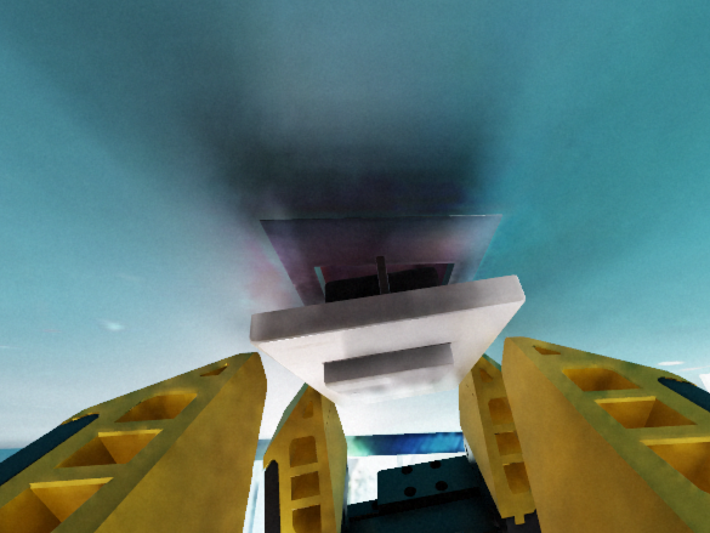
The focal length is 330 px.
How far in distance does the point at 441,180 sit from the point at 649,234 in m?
0.067

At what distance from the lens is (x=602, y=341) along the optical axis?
0.570 feet

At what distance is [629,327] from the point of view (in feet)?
0.501

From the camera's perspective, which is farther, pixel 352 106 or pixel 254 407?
pixel 254 407

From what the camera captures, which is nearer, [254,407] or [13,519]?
[13,519]

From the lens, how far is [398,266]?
10.94 inches

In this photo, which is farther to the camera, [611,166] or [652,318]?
[652,318]

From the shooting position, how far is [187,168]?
0.070 meters

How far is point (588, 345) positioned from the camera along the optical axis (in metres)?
0.180

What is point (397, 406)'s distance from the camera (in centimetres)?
38.8

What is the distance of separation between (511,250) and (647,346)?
0.535ft

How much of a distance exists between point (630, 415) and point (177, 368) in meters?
0.228

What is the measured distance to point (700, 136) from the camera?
2.20 inches

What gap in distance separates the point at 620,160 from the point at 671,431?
50 millimetres

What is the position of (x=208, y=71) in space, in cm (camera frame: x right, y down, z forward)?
(-2.2, -3.0, 5.2)

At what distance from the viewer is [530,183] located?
6.9cm

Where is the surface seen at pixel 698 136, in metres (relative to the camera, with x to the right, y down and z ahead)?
(0.068, -0.026, 0.056)
